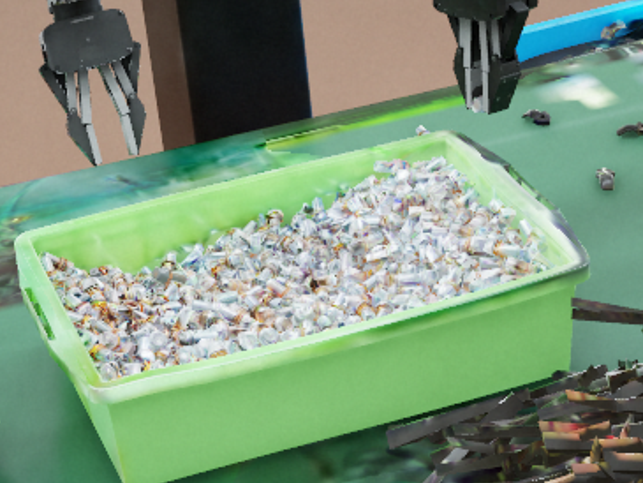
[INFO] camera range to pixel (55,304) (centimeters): 163
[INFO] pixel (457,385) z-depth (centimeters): 163
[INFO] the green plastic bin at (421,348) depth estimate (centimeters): 160
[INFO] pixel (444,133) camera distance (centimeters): 184
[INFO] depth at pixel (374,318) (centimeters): 160
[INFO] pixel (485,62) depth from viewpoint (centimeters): 178
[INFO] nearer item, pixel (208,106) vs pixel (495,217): pixel (495,217)
